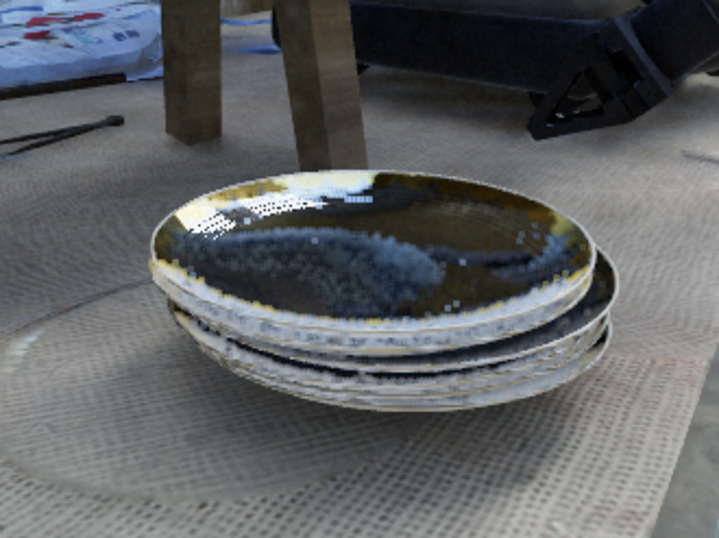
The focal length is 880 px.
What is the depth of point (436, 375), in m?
0.38
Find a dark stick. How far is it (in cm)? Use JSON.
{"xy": [62, 86], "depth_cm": 115.1}
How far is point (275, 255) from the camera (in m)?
0.46
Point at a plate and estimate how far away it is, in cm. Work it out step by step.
Location: (238, 264)
Edge pixels: (150, 253), (596, 253)
Size in pixels = 596 − 150 = 446 px
Physical size ≈ 20.6 cm
Depth = focal length × physical size ÷ size in pixels = 880 × 20.6 ÷ 446 = 40.6 cm
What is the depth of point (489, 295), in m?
0.40
